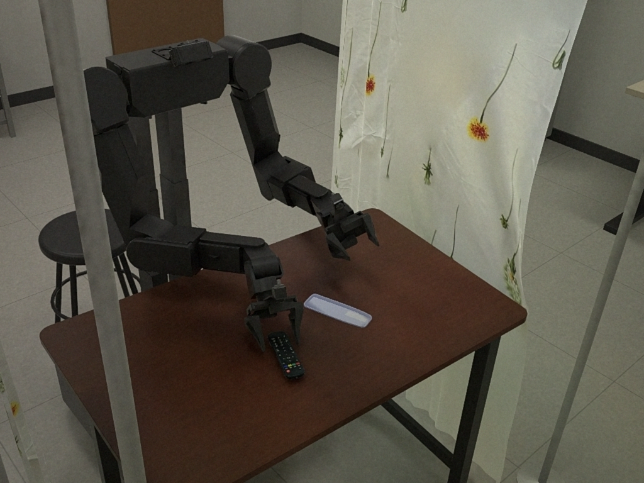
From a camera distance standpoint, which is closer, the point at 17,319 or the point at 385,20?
the point at 385,20

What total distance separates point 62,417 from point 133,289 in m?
0.489

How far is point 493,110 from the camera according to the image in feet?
5.308

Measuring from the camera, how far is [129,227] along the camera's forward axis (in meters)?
1.587

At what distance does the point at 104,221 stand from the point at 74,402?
5.680 ft

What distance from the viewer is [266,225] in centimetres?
334.8

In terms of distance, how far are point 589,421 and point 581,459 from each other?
0.184m

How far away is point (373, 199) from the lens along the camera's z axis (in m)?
2.159

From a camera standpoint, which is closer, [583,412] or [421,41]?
[421,41]

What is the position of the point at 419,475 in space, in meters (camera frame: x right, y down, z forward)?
(0.304, 0.726, 2.147)

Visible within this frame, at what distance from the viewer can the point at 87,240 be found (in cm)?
63.7

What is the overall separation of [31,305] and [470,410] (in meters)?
1.834

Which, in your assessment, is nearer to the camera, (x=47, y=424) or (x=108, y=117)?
(x=108, y=117)

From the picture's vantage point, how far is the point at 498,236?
1716 mm

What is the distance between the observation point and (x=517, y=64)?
60.35 inches

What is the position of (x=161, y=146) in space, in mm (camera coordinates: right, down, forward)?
(-430, -255, 1847)

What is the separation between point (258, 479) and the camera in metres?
2.110

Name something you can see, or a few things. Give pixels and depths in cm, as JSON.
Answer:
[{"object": "pale lavender remote cover", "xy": [336, 307], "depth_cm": 162.2}, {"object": "black remote control", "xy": [282, 349], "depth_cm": 147.8}]
